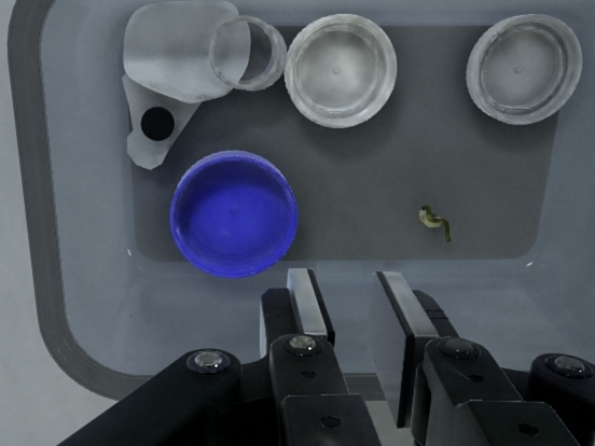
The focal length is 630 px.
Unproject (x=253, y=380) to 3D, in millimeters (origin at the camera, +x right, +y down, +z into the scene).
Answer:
(-8, 29, 115)

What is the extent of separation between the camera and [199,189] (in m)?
0.201

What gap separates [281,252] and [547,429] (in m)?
0.118

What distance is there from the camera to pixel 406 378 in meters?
0.131

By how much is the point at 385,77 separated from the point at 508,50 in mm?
39

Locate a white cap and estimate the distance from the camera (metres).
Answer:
(348,55), 0.193 metres

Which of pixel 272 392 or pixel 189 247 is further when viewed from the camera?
pixel 189 247

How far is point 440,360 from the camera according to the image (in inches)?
4.64

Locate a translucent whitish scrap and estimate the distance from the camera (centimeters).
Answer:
[219,49], 18.4 centimeters

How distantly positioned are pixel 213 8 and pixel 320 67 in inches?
1.48

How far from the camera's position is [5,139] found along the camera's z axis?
19.2cm

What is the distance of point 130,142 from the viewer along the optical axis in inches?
7.50

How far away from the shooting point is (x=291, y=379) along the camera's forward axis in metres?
0.107

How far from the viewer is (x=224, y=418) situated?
0.356 ft

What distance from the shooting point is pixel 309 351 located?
11.6 cm

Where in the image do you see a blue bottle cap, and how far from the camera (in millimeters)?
(238, 218), 206 millimeters

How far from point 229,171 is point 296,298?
0.071 meters

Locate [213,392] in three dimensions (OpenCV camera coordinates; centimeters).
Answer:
(-1.4, 2.8, 10.3)
